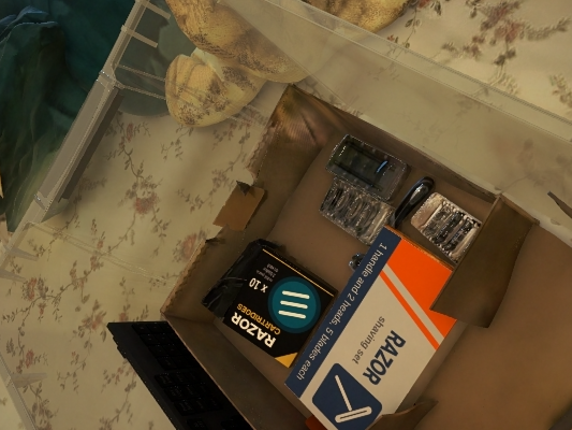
Does pixel 454,305 or pixel 238,278 sit farther from the camera? Reply in plain English.
Comparing how far pixel 454,305 and pixel 238,278 are from the camera, the farther is pixel 238,278.
What distance is the razor cartridge box near 287,291 from the camera at? Roughly is fine. Reply in plain English.
As far as I can tell, the razor cartridge box near 287,291 is 64 centimetres from the camera.
quick check: pixel 204,289 or pixel 345,397 closer to cam? Reply in plain English.
Comparing how far pixel 204,289 and pixel 345,397 are from the camera, the nearer is pixel 345,397.
What's the camera depth reading for pixel 18,22? Roughly is fine. Reply in plain English.
The distance between the lens and pixel 18,22 is 71 centimetres.
How far away from the viewer does pixel 443,205 sit? Roughly is fine. Reply in plain English.
The camera is separated from pixel 443,205 by 58 centimetres.
depth of pixel 248,235
Roughly is fine. Reply in plain English.
The camera is separated from pixel 248,235 by 69 centimetres.
